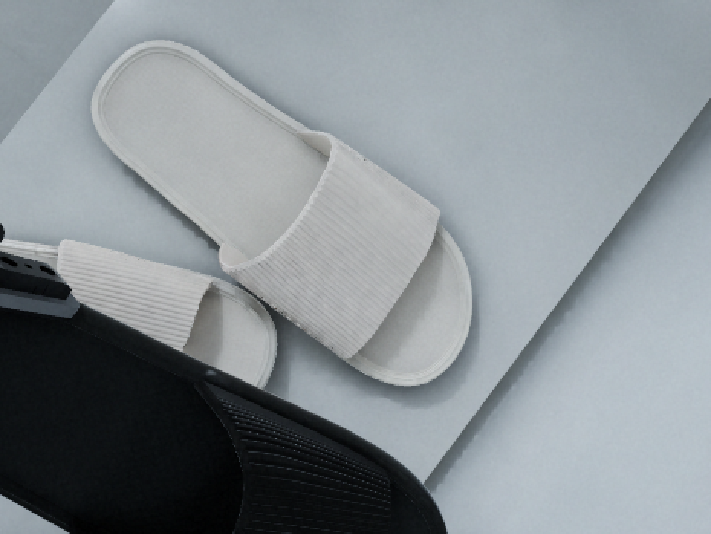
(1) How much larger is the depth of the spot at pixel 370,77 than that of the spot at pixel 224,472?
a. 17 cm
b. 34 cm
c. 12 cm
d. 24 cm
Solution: c
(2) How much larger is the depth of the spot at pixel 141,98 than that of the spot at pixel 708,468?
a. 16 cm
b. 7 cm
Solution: a
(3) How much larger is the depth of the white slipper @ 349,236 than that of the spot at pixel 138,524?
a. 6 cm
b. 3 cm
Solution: a
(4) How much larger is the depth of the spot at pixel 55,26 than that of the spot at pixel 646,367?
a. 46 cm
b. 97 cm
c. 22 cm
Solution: b
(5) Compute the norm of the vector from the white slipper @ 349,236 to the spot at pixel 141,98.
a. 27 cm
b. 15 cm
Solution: b
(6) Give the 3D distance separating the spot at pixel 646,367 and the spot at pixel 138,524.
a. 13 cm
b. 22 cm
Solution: b
